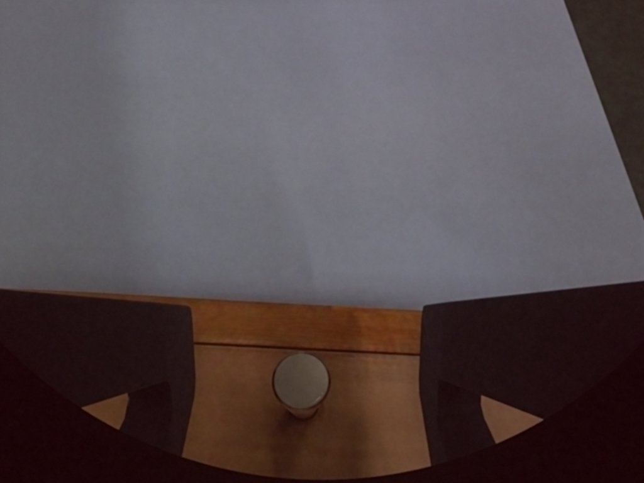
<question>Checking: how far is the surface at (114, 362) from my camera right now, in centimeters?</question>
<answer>Its depth is about 6.2 cm.</answer>
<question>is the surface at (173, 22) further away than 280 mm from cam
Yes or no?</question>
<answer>No</answer>
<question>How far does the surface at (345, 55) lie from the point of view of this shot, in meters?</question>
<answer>That's 0.169 m.</answer>
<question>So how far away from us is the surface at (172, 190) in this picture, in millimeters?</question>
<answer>The surface at (172, 190) sits about 156 mm away.</answer>
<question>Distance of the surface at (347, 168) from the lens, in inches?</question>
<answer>6.2 in or so.</answer>
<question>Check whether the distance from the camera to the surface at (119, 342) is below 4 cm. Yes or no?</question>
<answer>No</answer>
